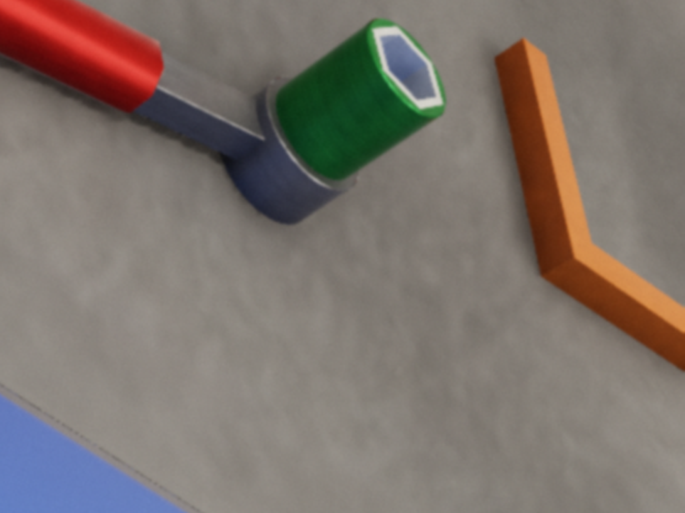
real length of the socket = 3.1 cm
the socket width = 2.2 cm
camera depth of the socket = 30.0 cm
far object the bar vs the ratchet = the bar
